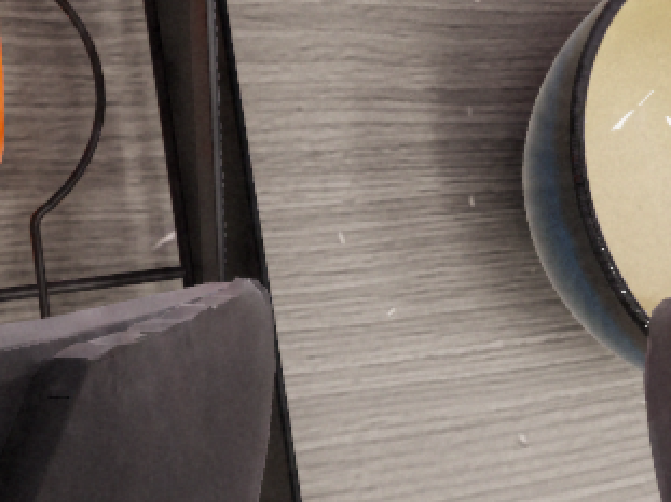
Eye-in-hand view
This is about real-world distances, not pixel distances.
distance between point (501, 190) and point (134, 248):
11 centimeters.
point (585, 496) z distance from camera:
32 centimeters.
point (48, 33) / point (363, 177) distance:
9 centimeters.
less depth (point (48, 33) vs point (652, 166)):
Point (48, 33).
